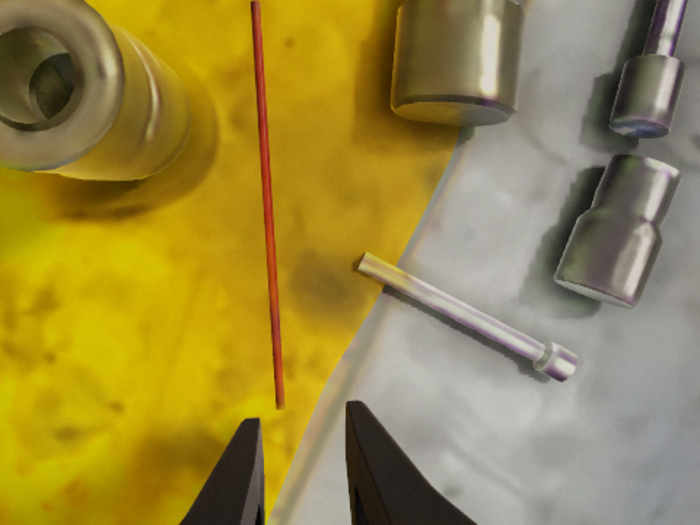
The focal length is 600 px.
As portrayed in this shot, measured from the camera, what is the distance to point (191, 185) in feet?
0.490

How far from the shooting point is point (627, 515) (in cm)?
16.7

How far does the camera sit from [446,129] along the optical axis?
155 millimetres

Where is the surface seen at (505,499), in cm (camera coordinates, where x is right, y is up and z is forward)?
(4.2, -6.4, 16.4)

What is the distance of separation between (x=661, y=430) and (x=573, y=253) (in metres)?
0.059

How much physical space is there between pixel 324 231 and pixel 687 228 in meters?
0.097

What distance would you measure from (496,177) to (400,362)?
0.055 metres

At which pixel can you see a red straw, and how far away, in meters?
(274, 315), 0.152 meters

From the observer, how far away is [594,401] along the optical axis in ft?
0.541

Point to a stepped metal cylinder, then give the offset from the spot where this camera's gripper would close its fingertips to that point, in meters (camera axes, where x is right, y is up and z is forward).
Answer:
(611, 269), offset (0.070, 0.031, 0.030)

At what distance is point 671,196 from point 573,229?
0.023 m

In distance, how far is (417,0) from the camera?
133 mm

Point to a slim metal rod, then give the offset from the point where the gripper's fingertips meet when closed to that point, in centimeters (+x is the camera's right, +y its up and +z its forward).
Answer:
(544, 353), offset (5.8, 0.9, 4.2)

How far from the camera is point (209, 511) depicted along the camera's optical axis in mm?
78

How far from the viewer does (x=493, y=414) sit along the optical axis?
0.533ft

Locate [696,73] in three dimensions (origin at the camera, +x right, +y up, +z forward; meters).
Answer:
(0.091, 0.050, 0.162)

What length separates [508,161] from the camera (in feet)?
0.522
